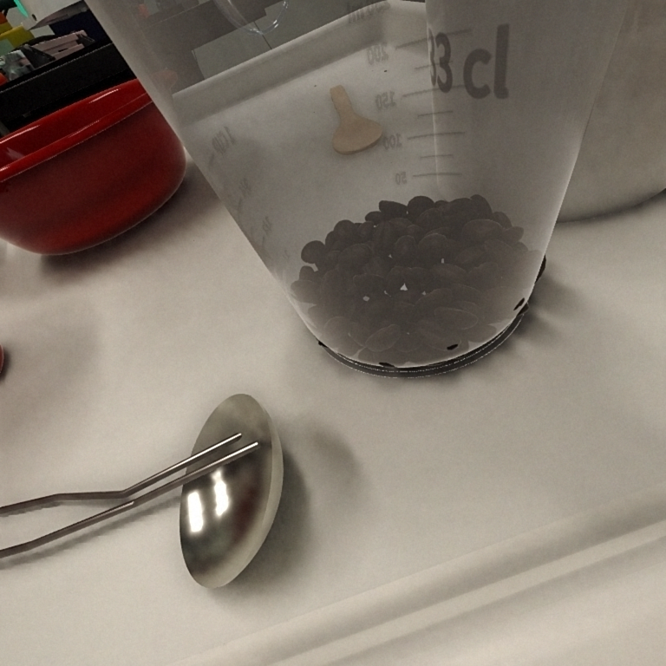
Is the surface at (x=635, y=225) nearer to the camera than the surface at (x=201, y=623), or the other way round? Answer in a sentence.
The surface at (x=201, y=623) is nearer the lens.

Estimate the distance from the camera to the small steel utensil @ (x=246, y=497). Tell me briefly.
Estimated at 81 mm.

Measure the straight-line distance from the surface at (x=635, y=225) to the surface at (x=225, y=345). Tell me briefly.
roughly 133 mm

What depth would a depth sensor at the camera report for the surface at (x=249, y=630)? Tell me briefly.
Approximately 66 mm.

